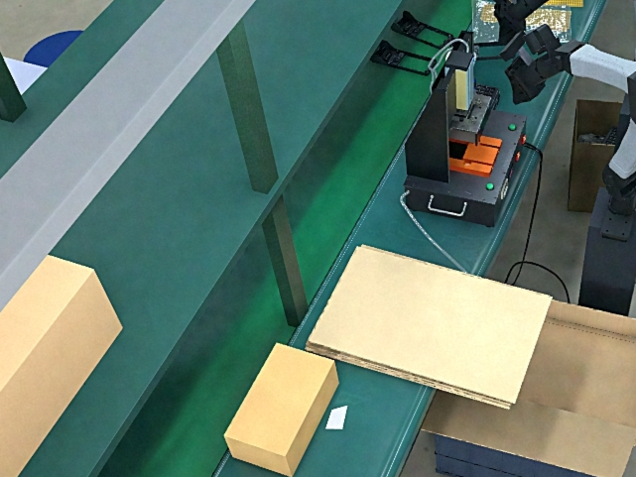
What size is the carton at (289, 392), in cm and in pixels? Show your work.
Actual span ≈ 25.6 cm
Edges: (254, 464), (309, 353)
Span in pixels = √((309 - 254)² + (464 - 353)²) = 124 px
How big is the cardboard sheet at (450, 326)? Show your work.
Actual span ≈ 48.3 cm
Edges: (335, 292), (533, 351)
Span in pixels = √((533 - 335)² + (351 - 292)²) = 207 px
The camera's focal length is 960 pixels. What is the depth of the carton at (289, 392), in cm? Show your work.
Distance = focal length · actual span / span in pixels = 960 · 25.6 / 124 = 198.2 cm
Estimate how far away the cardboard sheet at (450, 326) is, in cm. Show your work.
Distance = focal length · actual span / span in pixels = 960 · 48.3 / 207 = 224.0 cm
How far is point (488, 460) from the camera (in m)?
2.632
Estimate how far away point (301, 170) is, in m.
2.579
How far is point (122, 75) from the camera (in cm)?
104.5
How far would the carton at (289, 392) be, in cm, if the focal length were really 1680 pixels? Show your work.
Distance = focal length · actual span / span in pixels = 1680 · 25.6 / 124 = 346.8 cm
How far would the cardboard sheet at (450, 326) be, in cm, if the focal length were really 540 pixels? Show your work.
Distance = focal length · actual span / span in pixels = 540 · 48.3 / 207 = 126.0 cm
